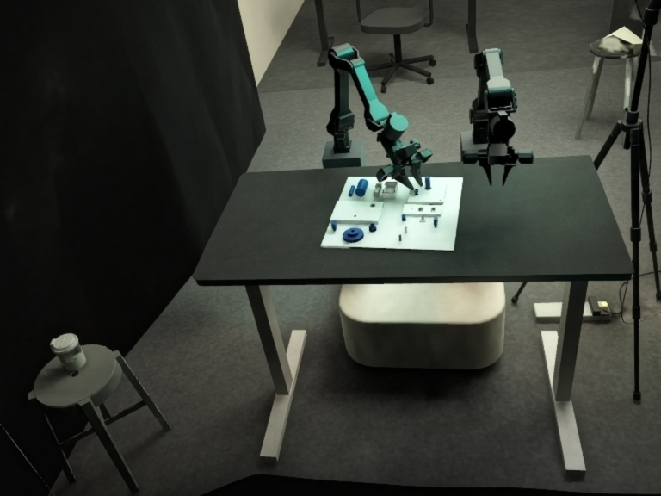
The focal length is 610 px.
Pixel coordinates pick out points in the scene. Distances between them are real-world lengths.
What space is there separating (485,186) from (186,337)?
159.2 centimetres

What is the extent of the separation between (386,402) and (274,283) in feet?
2.989

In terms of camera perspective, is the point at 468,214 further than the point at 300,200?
No

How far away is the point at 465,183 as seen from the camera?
195.2 centimetres

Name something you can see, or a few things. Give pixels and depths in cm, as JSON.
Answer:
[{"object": "stool", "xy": [57, 403], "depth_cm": 198.6}, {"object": "light stand", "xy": [626, 125], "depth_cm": 192.0}, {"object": "power strip", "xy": [596, 313], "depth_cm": 253.0}, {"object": "lidded cup", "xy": [70, 354], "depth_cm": 204.2}]

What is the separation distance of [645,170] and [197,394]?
190.9 centimetres

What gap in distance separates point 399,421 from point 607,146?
122.0 cm

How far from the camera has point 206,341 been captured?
2790mm

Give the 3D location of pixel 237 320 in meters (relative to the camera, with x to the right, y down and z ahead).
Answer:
(-0.436, 0.343, 2.872)

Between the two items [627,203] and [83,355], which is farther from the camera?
[627,203]

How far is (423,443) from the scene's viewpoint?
2.210m

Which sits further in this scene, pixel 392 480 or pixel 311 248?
pixel 392 480

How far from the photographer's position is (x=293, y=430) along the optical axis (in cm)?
233.3

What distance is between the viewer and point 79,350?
2.076 metres

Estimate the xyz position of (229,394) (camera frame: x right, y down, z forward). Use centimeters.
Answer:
(-41.8, 60.7, 252.0)

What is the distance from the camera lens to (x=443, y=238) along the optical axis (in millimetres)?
1733

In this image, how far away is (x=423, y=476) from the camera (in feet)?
6.917

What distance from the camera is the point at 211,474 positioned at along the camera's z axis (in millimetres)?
2231
